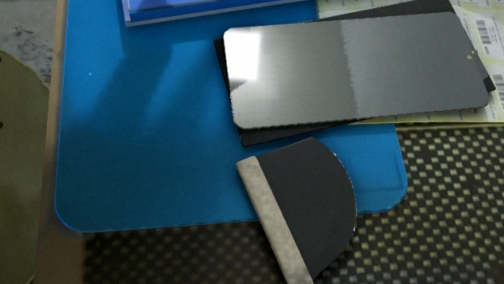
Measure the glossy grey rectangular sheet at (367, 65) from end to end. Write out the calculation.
Actual size ≈ 16.9 cm
Edge pixels: (229, 78), (481, 56)
Size in the image = √((481 - 229)² + (78 - 56)²) = 253 px
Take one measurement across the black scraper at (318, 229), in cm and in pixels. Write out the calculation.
Actual size ≈ 5.3 cm
Edge pixels: (273, 250), (356, 213)
Size in the image = √((356 - 273)² + (250 - 213)²) = 91 px
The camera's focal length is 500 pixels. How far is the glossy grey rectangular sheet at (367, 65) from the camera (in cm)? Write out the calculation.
Depth = focal length · actual size / size in the image = 500 · 16.9 / 253 = 33.4 cm
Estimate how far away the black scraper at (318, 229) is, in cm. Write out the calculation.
Depth = focal length · actual size / size in the image = 500 · 5.3 / 91 = 29.1 cm
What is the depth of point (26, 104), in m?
0.863
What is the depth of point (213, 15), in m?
0.349
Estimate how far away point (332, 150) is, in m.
0.310
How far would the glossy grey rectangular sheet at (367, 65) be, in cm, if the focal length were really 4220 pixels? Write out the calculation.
Depth = focal length · actual size / size in the image = 4220 · 16.9 / 253 = 281.9 cm
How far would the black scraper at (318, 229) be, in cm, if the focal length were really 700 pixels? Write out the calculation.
Depth = focal length · actual size / size in the image = 700 · 5.3 / 91 = 40.8 cm
